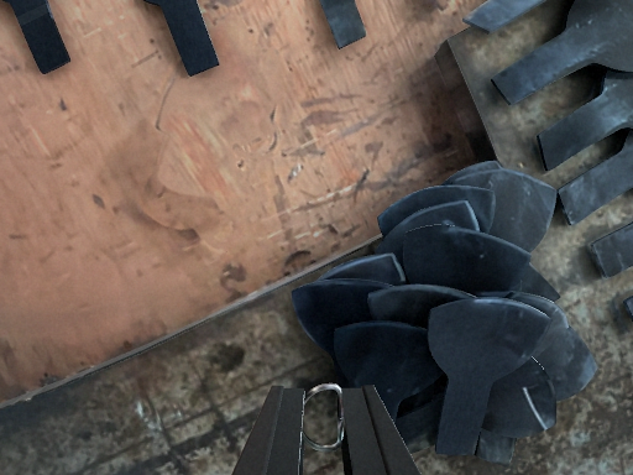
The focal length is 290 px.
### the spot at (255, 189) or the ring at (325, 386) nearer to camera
the ring at (325, 386)

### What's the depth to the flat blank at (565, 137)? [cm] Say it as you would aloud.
fifteen centimetres

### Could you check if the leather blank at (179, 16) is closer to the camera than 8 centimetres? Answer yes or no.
no

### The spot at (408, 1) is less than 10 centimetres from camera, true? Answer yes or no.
no

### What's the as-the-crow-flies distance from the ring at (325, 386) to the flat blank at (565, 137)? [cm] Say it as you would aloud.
seventeen centimetres

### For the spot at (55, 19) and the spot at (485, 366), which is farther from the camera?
the spot at (55, 19)

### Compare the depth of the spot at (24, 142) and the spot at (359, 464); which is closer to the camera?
the spot at (359, 464)

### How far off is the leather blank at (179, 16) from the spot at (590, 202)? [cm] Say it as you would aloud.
twenty-four centimetres

